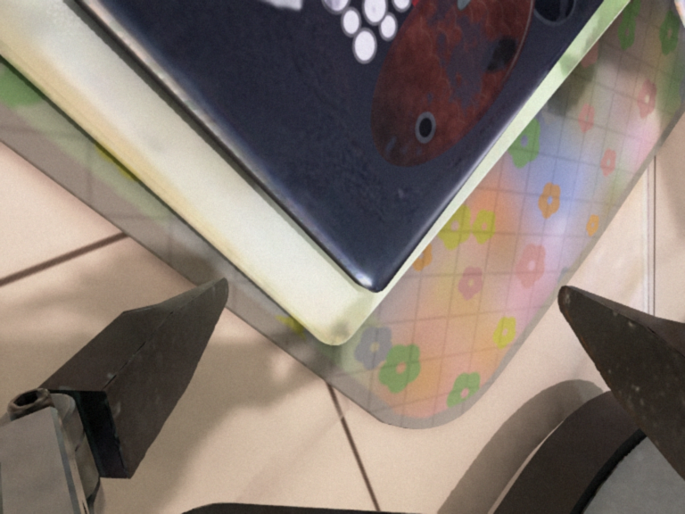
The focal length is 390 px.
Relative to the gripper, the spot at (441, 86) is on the right.
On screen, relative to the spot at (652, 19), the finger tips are lower.
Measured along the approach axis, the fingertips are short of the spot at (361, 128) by 6.8 cm.
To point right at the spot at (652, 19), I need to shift 24.3 cm right and 11.9 cm up.
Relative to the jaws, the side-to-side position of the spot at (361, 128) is 1.0 cm left.
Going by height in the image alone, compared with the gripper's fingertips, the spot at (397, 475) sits lower.
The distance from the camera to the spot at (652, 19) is 34.5 cm.
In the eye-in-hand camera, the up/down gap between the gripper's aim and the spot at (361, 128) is 4.2 cm up.
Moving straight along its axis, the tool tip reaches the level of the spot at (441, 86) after 9.7 cm.
